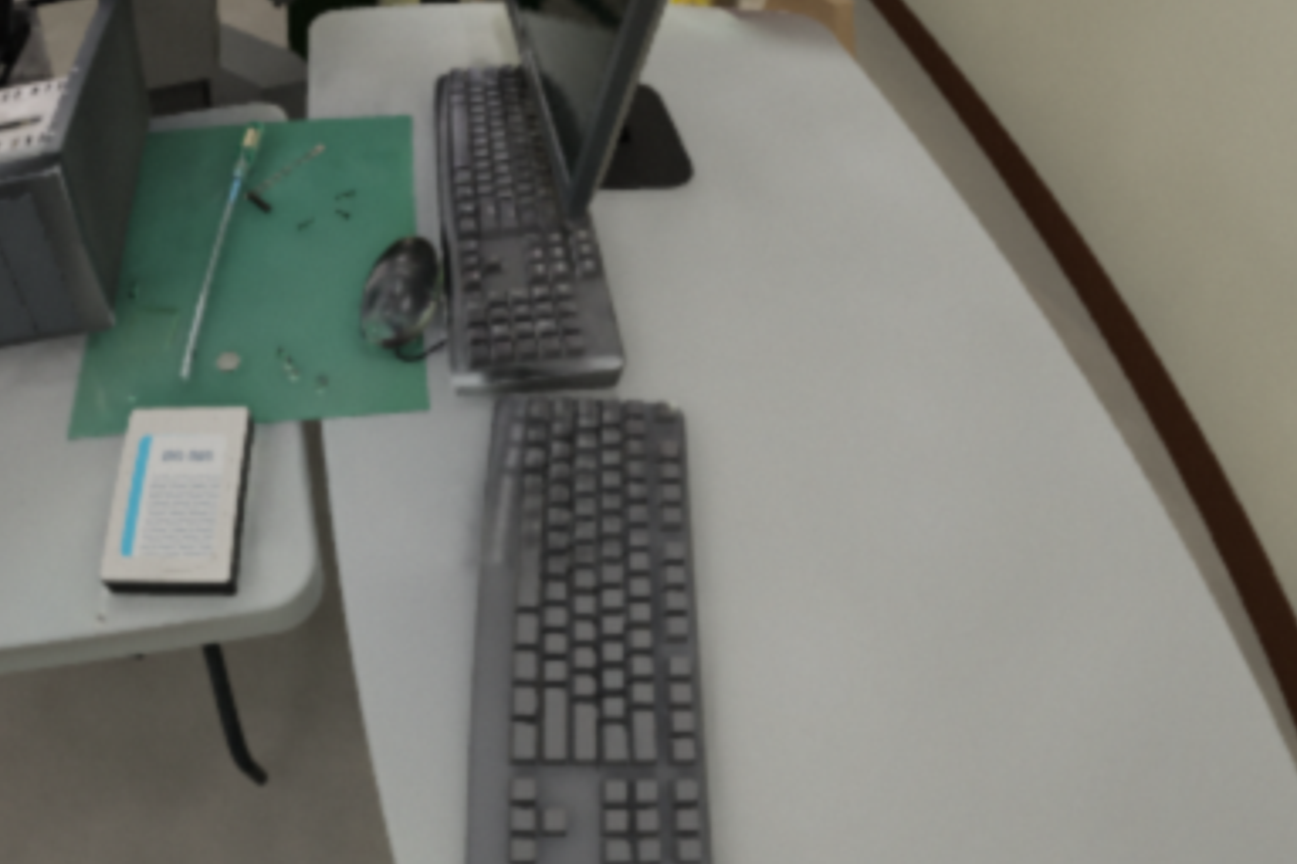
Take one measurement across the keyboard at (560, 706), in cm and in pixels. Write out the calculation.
Real span ~ 15.3 cm
Edges: (470, 706), (703, 706)
Span in the image = 703 - 470 = 233 px
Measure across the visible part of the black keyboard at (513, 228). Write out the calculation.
Real span ~ 14.0 cm
Edges: (440, 233), (592, 224)
Span in the image = sqrt((592 - 440)**2 + (233 - 224)**2) = 152 px
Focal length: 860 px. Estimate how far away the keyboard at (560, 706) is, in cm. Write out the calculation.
Distance from the camera = focal length * real span / span in the image = 860 * 15.3 / 233 = 56.5 cm
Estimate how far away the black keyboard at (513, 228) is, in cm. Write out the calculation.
Distance from the camera = focal length * real span / span in the image = 860 * 14.0 / 152 = 79.2 cm
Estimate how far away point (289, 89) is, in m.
1.304
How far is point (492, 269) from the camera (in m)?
0.729
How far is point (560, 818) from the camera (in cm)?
48.2
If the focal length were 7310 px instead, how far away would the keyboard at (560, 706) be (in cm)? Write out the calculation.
Distance from the camera = focal length * real span / span in the image = 7310 * 15.3 / 233 = 480.0 cm
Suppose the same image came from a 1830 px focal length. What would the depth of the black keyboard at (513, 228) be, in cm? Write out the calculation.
Distance from the camera = focal length * real span / span in the image = 1830 * 14.0 / 152 = 168.6 cm
